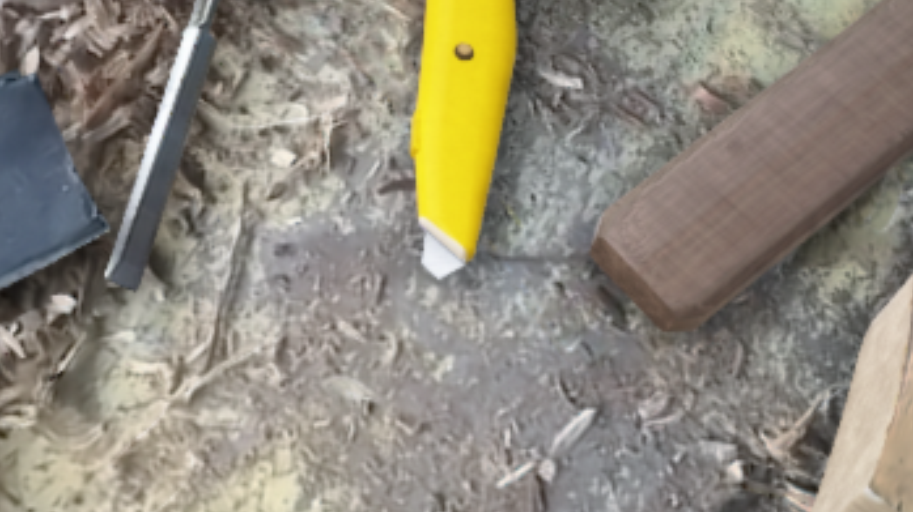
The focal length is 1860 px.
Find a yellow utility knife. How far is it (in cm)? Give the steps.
Pixel: (448, 64)
Edge pixels: (418, 79), (509, 86)
Span in pixels = sqrt((509 - 418)^2 + (86 - 79)^2) = 91 px
Actual span ≈ 3.1 cm
Distance from the camera = focal length * actual span / span in pixels = 1860 * 3.1 / 91 = 63.4 cm
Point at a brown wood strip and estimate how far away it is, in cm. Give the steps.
Pixel: (691, 236)
Edge pixels: (778, 78), (867, 190)
Span in pixels = sqrt((867 - 778)^2 + (190 - 78)^2) = 143 px
Actual span ≈ 4.9 cm
Distance from the camera = focal length * actual span / span in pixels = 1860 * 4.9 / 143 = 63.7 cm
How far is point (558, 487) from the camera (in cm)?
58.4
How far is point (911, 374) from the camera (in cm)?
55.3
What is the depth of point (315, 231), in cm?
60.8
